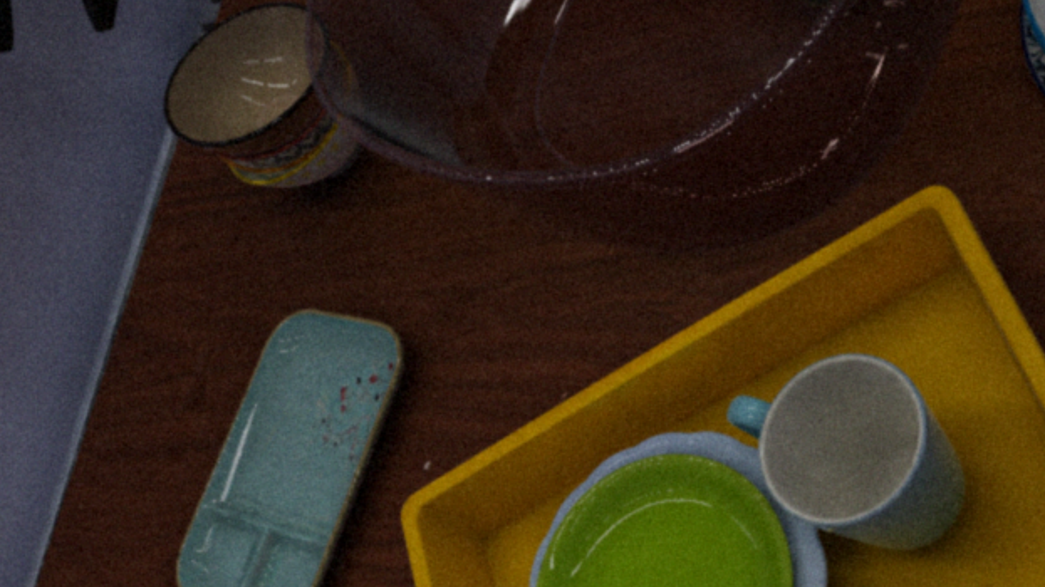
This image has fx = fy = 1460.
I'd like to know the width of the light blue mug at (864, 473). Somewhere near 84 mm.
